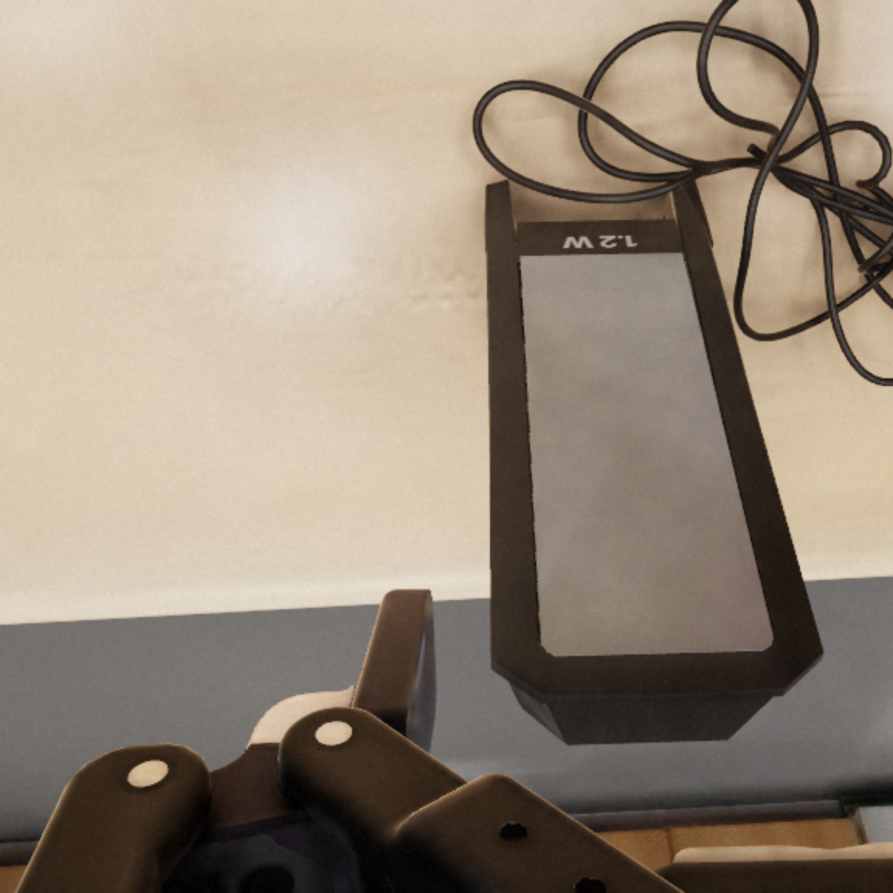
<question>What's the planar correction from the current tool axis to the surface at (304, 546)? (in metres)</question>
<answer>Left by 0.112 metres / down by 0.081 metres</answer>
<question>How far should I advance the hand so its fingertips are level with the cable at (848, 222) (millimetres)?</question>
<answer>Approximately 156 millimetres</answer>
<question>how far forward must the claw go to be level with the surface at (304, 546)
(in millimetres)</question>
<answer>Approximately 218 millimetres</answer>
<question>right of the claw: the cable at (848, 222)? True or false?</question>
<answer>True</answer>
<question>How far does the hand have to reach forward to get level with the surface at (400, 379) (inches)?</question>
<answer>Approximately 7.2 inches</answer>
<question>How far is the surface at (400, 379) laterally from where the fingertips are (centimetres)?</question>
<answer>Left by 6.6 centimetres</answer>
